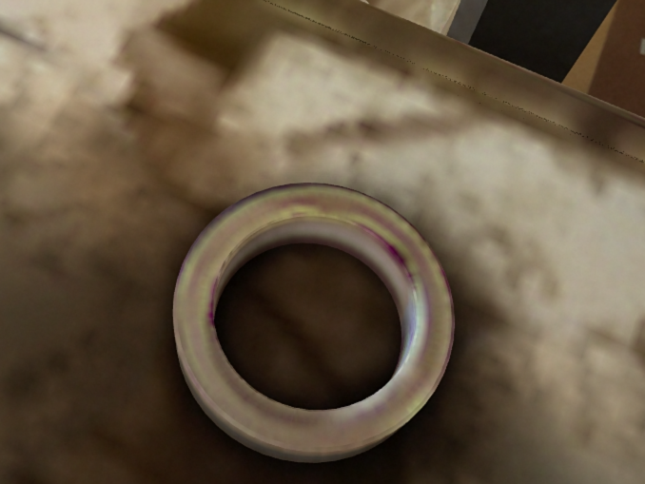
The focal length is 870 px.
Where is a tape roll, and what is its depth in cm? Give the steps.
Position in the image: (318, 441)
Opposite edges: (173, 322), (454, 322)
Span in the image = 454 - 173 = 281 px
Real span ~ 4.9 cm
Depth = focal length * real span / span in the image = 870 * 4.9 / 281 = 15.2 cm
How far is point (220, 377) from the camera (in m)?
0.147
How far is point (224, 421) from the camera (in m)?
0.147
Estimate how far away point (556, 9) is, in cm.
31.2
